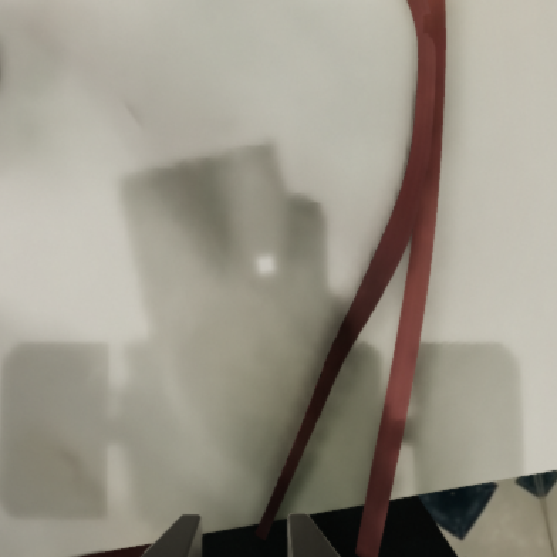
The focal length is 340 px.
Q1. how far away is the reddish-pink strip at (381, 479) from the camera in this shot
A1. 5.5 inches

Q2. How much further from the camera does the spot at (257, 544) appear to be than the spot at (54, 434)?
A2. 2.8 inches

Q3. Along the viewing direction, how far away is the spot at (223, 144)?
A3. 5.3 inches

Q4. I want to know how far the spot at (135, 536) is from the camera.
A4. 5.5 inches

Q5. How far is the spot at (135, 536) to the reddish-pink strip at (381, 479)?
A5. 3.9 inches

